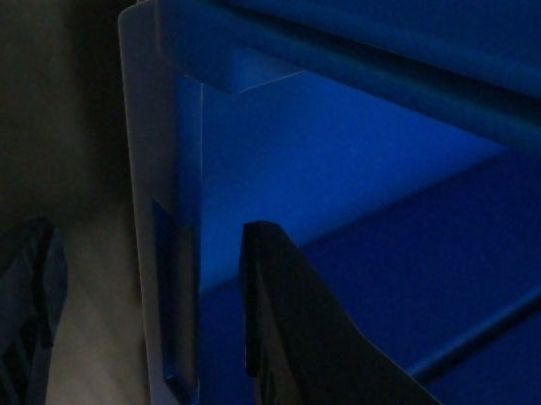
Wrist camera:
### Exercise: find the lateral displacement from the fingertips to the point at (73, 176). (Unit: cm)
Roughly 1.7 centimetres to the left for the point at (73, 176).

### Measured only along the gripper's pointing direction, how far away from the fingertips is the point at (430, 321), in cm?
Approximately 2.3 centimetres.

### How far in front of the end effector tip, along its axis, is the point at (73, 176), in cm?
About 2.0 centimetres.

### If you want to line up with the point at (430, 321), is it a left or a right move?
Hmm, right.

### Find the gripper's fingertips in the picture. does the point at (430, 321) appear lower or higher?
In the picture, the point at (430, 321) appears lower than the gripper's fingertips.

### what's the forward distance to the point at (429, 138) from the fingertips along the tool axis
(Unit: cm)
7.0 centimetres along the approach axis.

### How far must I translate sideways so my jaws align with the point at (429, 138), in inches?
From here, 2.7 inches to the right.

